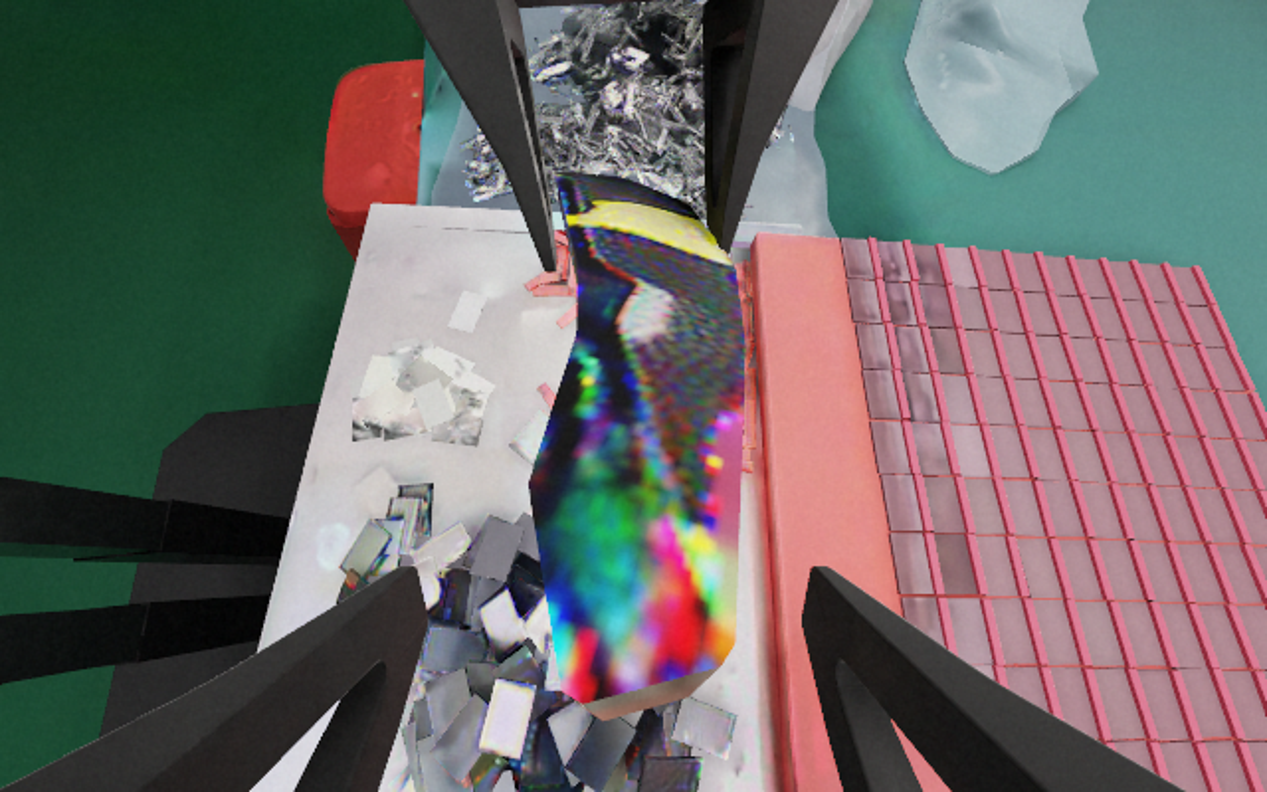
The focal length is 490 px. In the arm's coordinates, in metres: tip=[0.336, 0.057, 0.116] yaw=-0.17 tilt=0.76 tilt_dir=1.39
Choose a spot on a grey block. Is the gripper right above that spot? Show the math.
Grey block: pixel (501, 551)
Spot straight below the gripper: (616, 588)
Offset right in the picture ≈ -0.063 m
Offset up in the picture ≈ 0.014 m
Picture right, in the arm's axes = (cos(yaw), sin(yaw)) = (cos(-0.17), sin(-0.17)) = (0.986, -0.169)
Picture up, in the arm's axes = (-sin(yaw), cos(yaw)) = (0.169, 0.986)
Move = offset right * picture right + offset up * picture up = -0.063 * (0.986, -0.169) + 0.014 * (0.169, 0.986) = (-0.060, 0.024) m
Target = tip + move = (0.336, 0.057) + (-0.060, 0.024) = (0.276, 0.081) m
Length of the move = sqrt((-0.060)^2 + 0.024^2) = 0.065 m
Lined up (within 0.02 m)? 0.065 >= 0.02, so no
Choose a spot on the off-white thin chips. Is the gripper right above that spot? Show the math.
Off-white thin chips: pixel (390, 410)
Spot straight below the gripper: (616, 588)
Offset right in the picture ≈ -0.140 m
Offset up in the picture ≈ 0.095 m
Picture right, in the arm's axes = (cos(yaw), sin(yaw)) = (cos(-0.17), sin(-0.17)) = (0.986, -0.169)
Picture up, in the arm's axes = (-sin(yaw), cos(yaw)) = (0.169, 0.986)
Move = offset right * picture right + offset up * picture up = -0.140 * (0.986, -0.169) + 0.095 * (0.169, 0.986) = (-0.122, 0.117) m
Target = tip + move = (0.336, 0.057) + (-0.122, 0.117) = (0.214, 0.174) m
Length of the move = sqrt((-0.122)^2 + 0.117^2) = 0.169 m
Lined up (within 0.02 m)? 0.169 >= 0.02, so no
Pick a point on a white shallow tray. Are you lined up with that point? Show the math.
White shallow tray: pixel (394, 250)
Spot straight below the gripper: (616, 588)
Offset right in the picture ≈ -0.158 m
Offset up in the picture ≈ 0.212 m
Picture right, in the arm's axes = (cos(yaw), sin(yaw)) = (cos(-0.17), sin(-0.17)) = (0.986, -0.169)
Picture up, in the arm's axes = (-sin(yaw), cos(yaw)) = (0.169, 0.986)
Move = offset right * picture right + offset up * picture up = -0.158 * (0.986, -0.169) + 0.212 * (0.169, 0.986) = (-0.120, 0.236) m
Target = tip + move = (0.336, 0.057) + (-0.120, 0.236) = (0.216, 0.293) m
Length of the move = sqrt((-0.120)^2 + 0.236^2) = 0.265 m
Lined up (within 0.02 m)? 0.265 >= 0.02, so no
